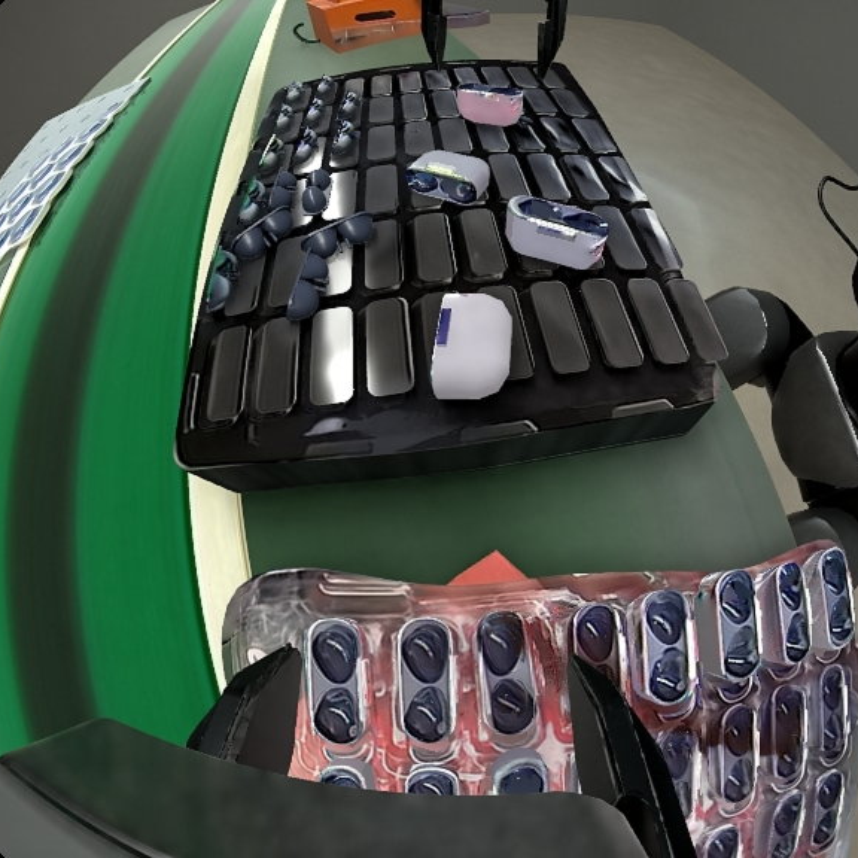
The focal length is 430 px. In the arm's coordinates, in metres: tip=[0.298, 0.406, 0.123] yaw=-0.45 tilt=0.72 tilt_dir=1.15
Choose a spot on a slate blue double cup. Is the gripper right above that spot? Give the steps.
Slate blue double cup: at (319, 198)
Where the gripper would land: (441, 642)
Error right in the picture ≈ -0.092 m
Error up in the picture ≈ 0.269 m
Picture right, in the arm's axes = (cos(yaw), sin(yaw)) = (cos(-0.45), sin(-0.45)) = (0.900, -0.435)
Picture up, in the arm's axes = (-sin(yaw), cos(yaw)) = (0.435, 0.900)
Move = error right × picture right + error up × picture up = -0.092 × (0.900, -0.435) + 0.269 × (0.435, 0.900) = (0.034, 0.282) m
New position = tip + move = (0.298, 0.406) + (0.034, 0.282) = (0.332, 0.688) m
Length of the move = √(0.034² + 0.282²) = 0.284 m
Lined up (within 0.02 m)? 0.284 ≥ 0.02, so no
